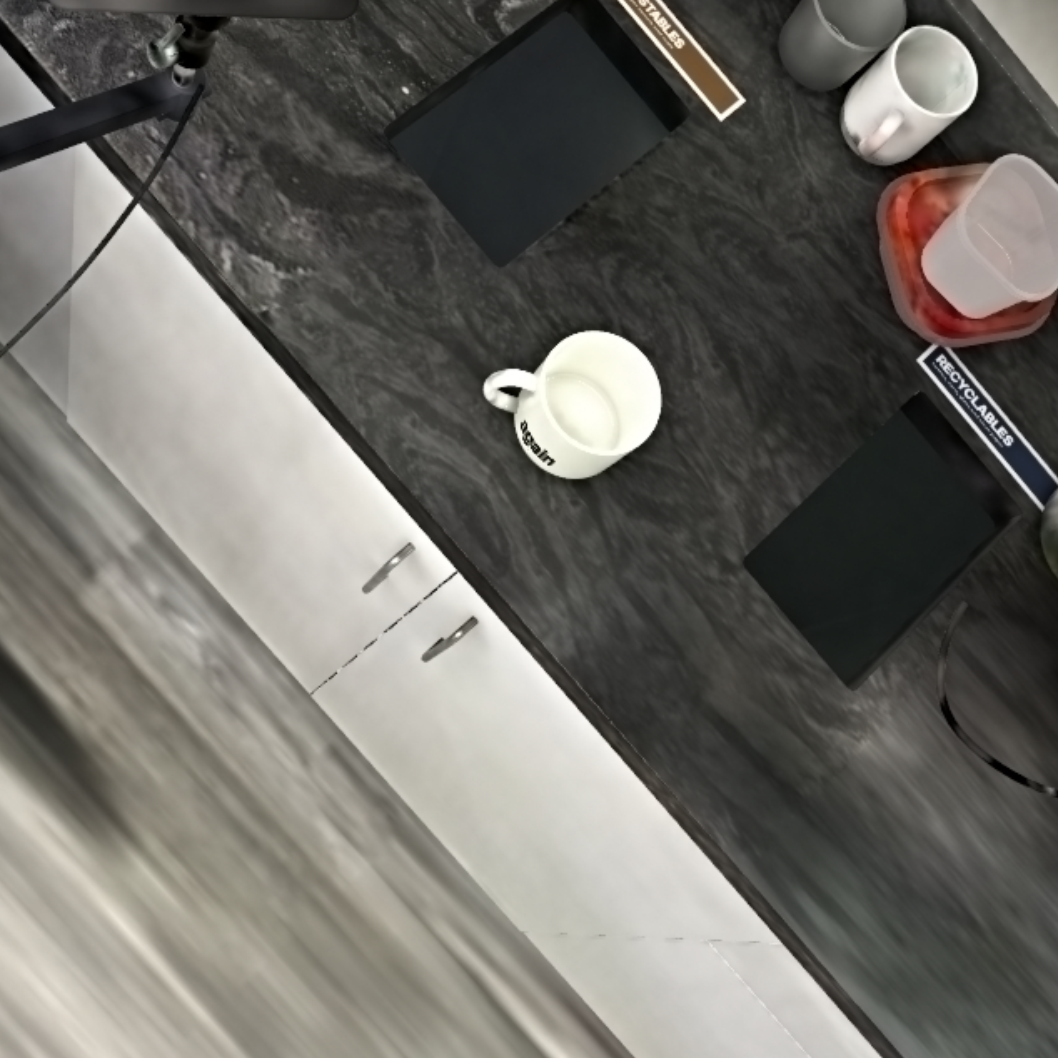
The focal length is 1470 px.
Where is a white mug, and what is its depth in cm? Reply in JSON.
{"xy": [945, 89], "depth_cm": 125.2}
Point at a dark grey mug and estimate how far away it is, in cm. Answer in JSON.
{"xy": [845, 9], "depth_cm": 127.2}
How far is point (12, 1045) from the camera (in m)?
1.80
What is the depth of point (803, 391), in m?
1.23
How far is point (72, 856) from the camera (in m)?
1.85
